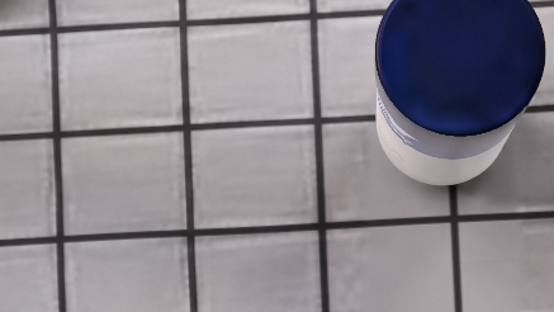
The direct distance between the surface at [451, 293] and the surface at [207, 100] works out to 11 centimetres.
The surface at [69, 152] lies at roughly 81 centimetres from the camera.
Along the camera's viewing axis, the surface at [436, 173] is 75 centimetres out.
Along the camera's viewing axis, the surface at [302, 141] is 80 centimetres out.
